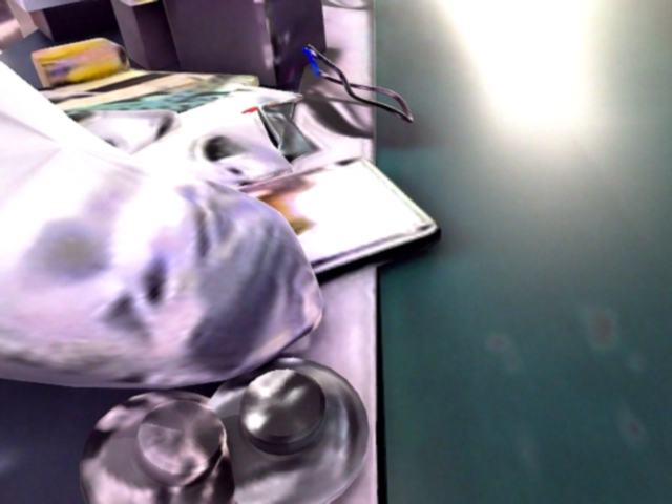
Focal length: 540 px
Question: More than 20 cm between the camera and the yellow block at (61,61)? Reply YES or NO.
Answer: YES

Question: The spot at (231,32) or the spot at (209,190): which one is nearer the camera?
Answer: The spot at (209,190)

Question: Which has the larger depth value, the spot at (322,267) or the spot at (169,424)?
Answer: The spot at (322,267)

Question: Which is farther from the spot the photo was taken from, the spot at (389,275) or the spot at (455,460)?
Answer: The spot at (389,275)

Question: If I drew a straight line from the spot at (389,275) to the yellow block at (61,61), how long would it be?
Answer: 32.9 cm

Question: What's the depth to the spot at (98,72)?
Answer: 42.3 cm

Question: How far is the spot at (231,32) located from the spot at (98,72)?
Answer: 11.3 cm

